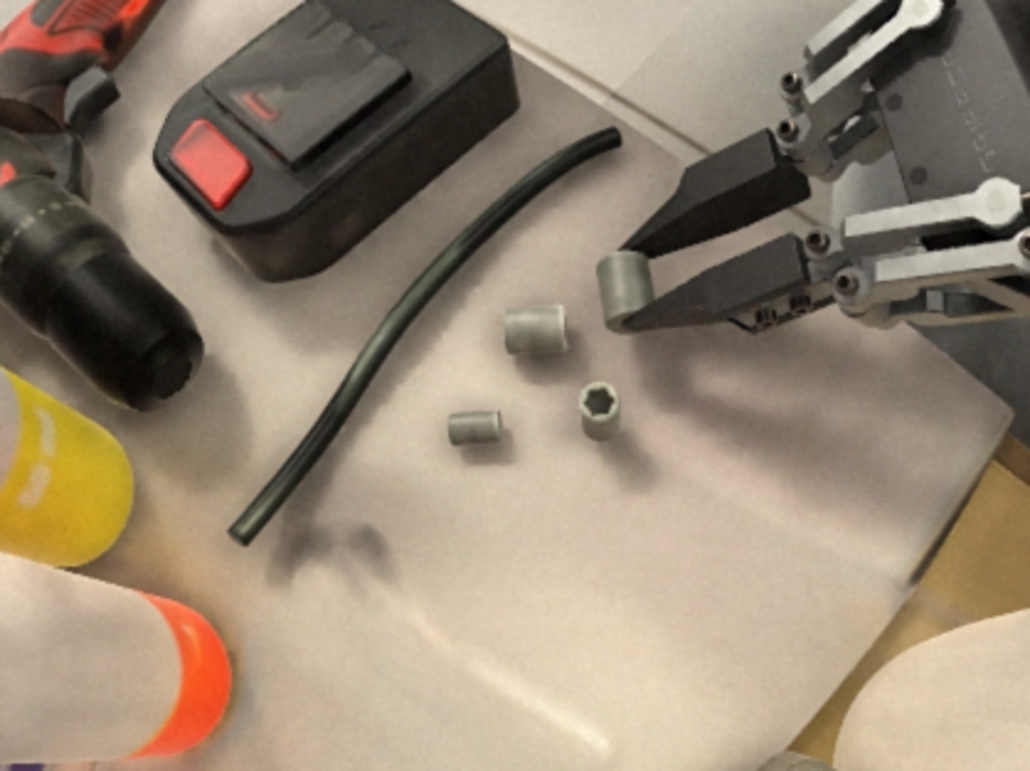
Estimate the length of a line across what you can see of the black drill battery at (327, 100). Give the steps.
Real span ≈ 7.6 cm
Edge pixels: (266, 27), (410, 199)
Apparent span = √((410 - 266)² + (199 - 27)²) = 224 px
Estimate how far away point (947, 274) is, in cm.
16.1
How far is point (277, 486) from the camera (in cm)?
25.8
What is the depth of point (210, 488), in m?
0.28
